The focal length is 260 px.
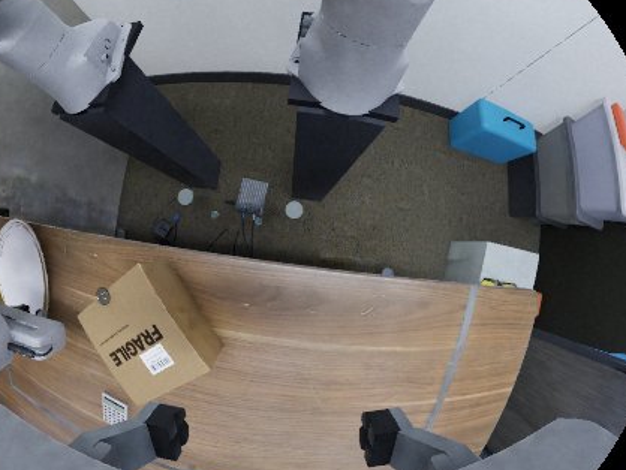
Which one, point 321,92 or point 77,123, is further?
point 77,123

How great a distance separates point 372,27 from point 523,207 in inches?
60.93

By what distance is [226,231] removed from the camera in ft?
3.936

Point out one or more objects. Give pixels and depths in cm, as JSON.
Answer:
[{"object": "white-grey box", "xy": [457, 267], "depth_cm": 119.2}, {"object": "light grey calculator", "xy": [111, 410], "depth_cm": 31.8}, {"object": "brown cardboard packing box", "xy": [180, 348], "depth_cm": 26.7}]

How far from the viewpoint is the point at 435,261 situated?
4.249ft

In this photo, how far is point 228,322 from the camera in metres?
0.355

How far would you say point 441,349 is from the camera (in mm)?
386

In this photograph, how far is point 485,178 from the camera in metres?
1.340

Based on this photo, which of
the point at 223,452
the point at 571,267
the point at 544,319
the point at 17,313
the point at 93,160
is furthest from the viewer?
the point at 544,319

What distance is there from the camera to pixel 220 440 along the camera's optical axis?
13.69 inches

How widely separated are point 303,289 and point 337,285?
49 millimetres

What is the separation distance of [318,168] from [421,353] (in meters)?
0.502

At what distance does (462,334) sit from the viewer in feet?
1.278

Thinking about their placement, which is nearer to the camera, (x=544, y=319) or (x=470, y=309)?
(x=470, y=309)

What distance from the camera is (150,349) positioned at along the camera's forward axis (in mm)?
263

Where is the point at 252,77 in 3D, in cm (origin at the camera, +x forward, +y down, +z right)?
(116.4, -81.2, -29.3)

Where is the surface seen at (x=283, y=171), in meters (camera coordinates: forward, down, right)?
(1.229, -0.303, -0.136)

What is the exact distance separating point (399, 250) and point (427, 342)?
93.0 centimetres
